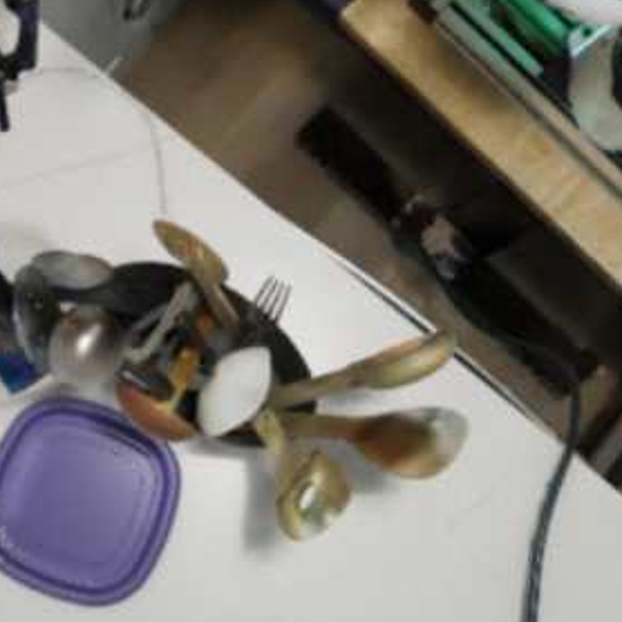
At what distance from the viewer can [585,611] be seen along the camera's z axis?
3.630ft

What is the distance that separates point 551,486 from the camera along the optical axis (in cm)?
108.5

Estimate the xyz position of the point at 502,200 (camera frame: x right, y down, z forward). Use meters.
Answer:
(0.262, -0.155, 1.646)

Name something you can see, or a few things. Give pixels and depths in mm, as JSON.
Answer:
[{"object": "metal ladle", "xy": [86, 347], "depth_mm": 801}, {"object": "purple lid", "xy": [43, 531], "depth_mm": 1055}]

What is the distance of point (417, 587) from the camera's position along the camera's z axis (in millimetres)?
1091

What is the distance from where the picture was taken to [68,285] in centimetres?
85.2

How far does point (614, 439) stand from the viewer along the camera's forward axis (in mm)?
2064

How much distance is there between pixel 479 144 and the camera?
1.343 meters

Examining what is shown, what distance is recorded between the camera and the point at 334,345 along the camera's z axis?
110.5 centimetres

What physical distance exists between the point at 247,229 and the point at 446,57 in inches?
15.27

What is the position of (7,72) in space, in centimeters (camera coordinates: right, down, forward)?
(-21.4, -16.8, 80.1)

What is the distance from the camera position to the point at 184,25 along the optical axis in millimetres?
2058
